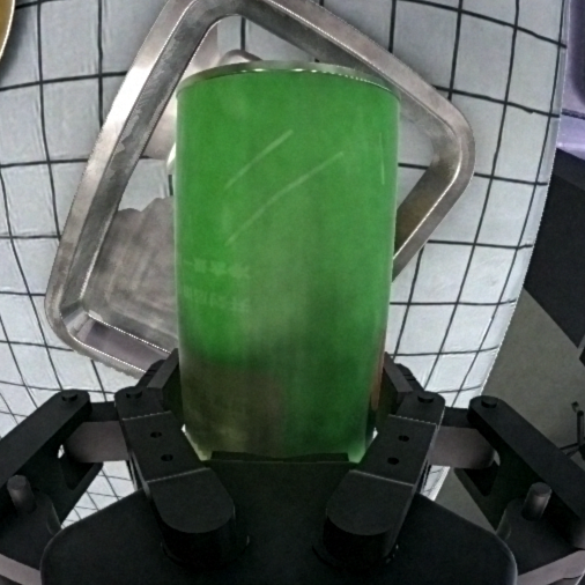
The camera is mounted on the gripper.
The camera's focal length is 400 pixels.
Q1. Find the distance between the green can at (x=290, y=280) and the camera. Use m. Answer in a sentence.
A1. The camera is 0.091 metres from the green can at (x=290, y=280).

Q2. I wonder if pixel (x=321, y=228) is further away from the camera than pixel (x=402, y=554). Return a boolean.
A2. True

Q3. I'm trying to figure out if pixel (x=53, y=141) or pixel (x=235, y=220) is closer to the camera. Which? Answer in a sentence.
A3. Pixel (x=235, y=220) sits closer.

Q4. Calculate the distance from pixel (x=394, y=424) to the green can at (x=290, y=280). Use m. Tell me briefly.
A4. 0.041 metres or so.

